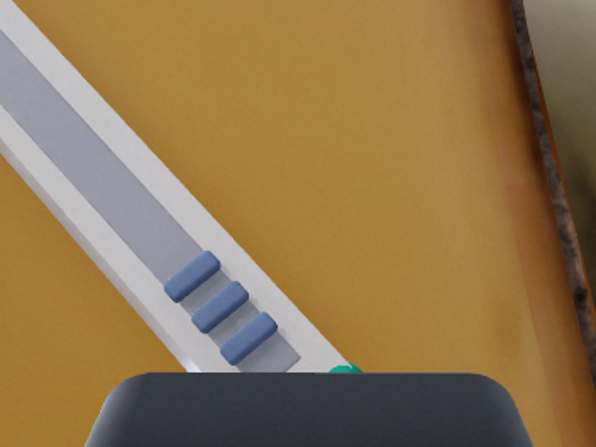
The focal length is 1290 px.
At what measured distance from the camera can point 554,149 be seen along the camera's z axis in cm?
24.4

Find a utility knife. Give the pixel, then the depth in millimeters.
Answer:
(75, 171), 218 millimeters

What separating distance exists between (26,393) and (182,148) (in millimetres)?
51

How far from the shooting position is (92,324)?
0.721 feet

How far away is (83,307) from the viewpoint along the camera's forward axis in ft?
0.72

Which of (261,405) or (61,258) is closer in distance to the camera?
(261,405)

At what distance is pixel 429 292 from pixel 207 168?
4.5 centimetres

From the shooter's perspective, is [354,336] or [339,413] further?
[354,336]

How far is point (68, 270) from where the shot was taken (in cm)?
22.3

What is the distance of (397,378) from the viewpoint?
0.07 metres

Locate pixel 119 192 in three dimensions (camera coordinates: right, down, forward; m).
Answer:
(-0.030, -0.005, 0.217)

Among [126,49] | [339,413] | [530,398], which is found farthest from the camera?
[126,49]

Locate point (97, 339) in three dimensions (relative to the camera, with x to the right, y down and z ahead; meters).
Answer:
(-0.034, 0.020, 0.219)

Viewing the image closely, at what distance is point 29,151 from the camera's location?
0.22 m

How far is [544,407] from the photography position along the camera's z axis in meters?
0.22

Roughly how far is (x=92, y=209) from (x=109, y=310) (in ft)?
0.06

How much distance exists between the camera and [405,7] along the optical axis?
0.811ft
